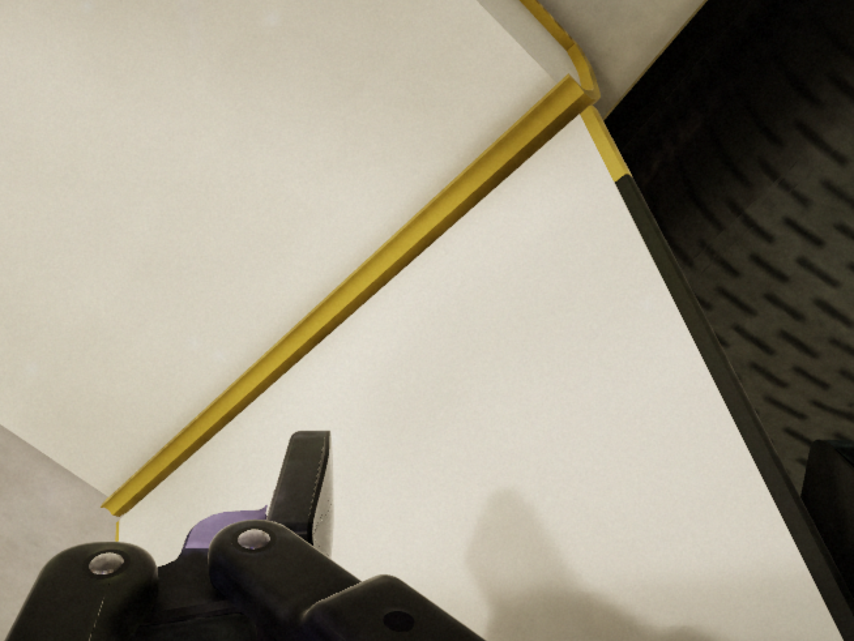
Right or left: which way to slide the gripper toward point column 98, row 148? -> My answer: left.
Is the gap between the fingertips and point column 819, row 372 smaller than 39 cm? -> yep
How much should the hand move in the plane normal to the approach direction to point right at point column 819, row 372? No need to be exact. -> Go 14 cm right and 5 cm down.
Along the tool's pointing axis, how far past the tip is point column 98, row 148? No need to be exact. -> It's 10 cm.
